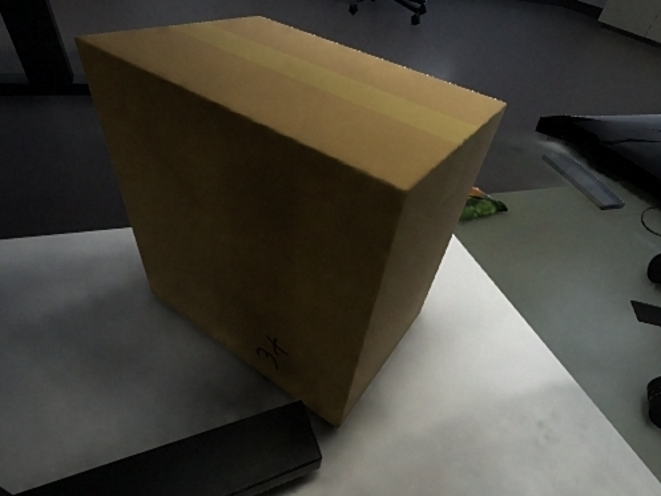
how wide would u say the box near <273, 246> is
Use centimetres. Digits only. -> 37.9
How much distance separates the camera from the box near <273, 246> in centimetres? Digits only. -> 33.1
